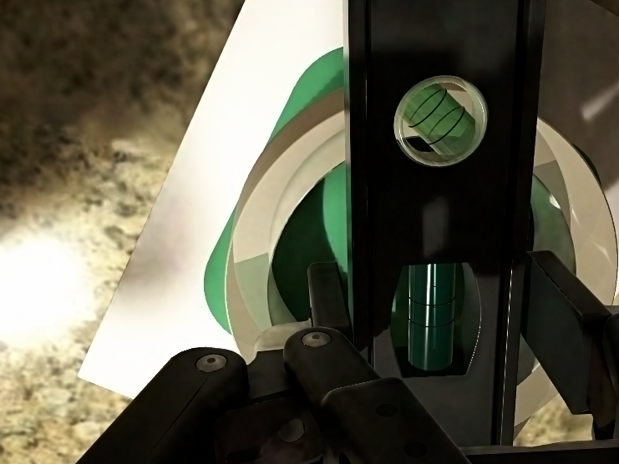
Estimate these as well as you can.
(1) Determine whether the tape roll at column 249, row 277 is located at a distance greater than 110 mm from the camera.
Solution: yes
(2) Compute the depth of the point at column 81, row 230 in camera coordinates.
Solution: 270 mm
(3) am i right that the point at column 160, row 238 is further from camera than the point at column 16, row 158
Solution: no
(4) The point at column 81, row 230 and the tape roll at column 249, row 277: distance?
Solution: 123 mm
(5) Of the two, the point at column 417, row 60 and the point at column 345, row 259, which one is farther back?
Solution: the point at column 345, row 259
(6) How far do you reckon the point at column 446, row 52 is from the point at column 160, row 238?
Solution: 99 mm
